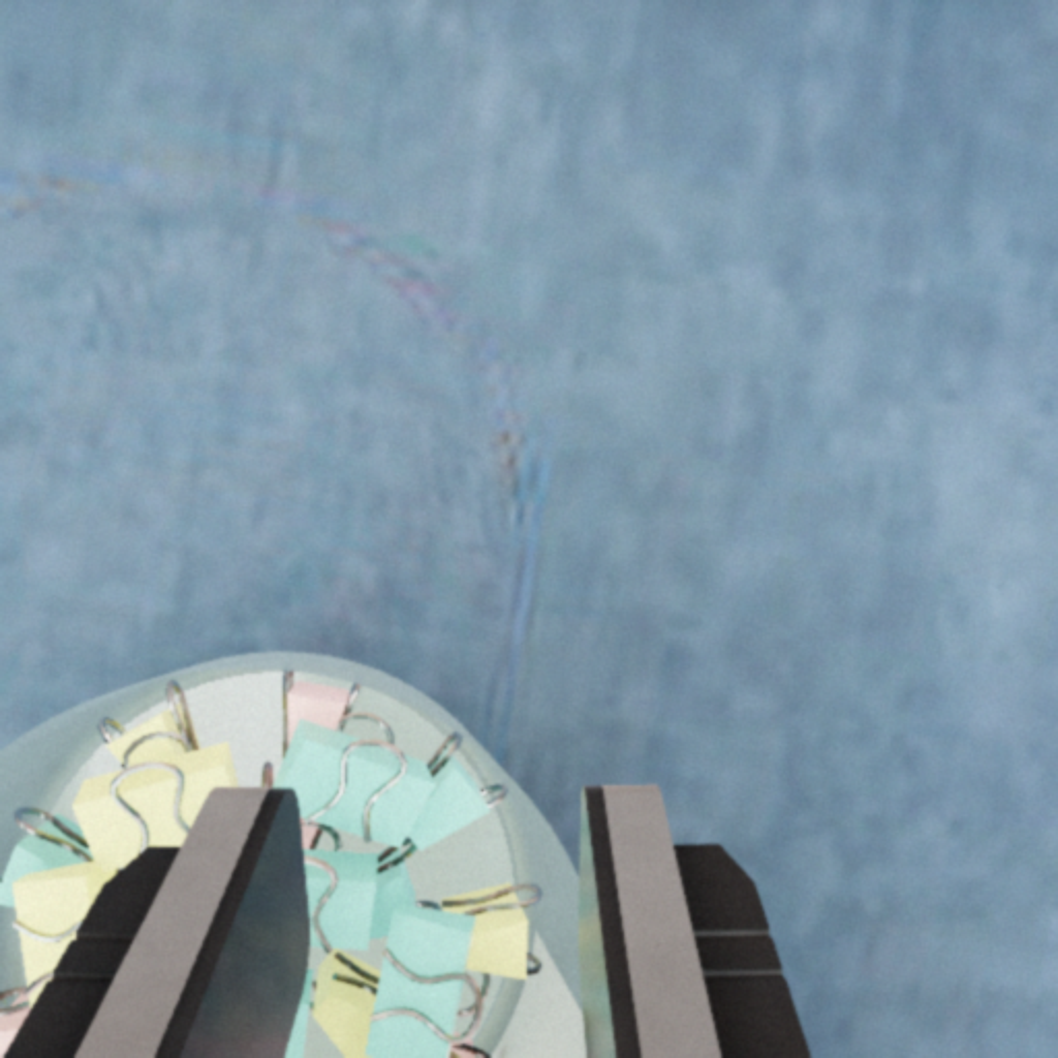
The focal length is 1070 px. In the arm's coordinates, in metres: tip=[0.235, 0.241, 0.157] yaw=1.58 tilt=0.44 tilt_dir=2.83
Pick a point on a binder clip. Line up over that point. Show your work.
Binder clip: pixel (176, 713)
Spot straight below the gripper: (408, 779)
Error right in the picture ≈ -0.035 m
Error up in the picture ≈ 0.009 m
Picture right, in the arm's axes = (cos(yaw), sin(yaw)) = (cos(1.58), sin(1.58)) = (-0.009, 1.000)
Picture up, in the arm's axes = (-sin(yaw), cos(yaw)) = (-1.000, -0.009)
Move = error right × picture right + error up × picture up = -0.035 × (-0.009, 1.000) + 0.009 × (-1.000, -0.009) = (-0.009, -0.035) m
Target = tip + move = (0.235, 0.241) + (-0.009, -0.035) = (0.226, 0.206) m
Distance to move = √((-0.009)² + (-0.035)²) = 0.036 m
Lined up to begin with (within 0.02 m)? 0.036 ≥ 0.02, so no
